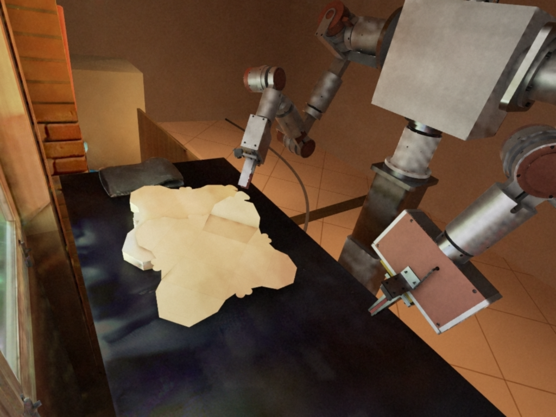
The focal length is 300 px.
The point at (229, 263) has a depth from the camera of 66 cm.
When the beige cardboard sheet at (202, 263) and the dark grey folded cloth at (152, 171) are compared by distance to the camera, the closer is the beige cardboard sheet.
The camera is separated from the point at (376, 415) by 49 cm.
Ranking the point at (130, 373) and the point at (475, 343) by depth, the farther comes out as the point at (475, 343).
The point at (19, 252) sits 70 cm from the camera.
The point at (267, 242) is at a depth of 74 cm.
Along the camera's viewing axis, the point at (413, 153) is 82 cm out.
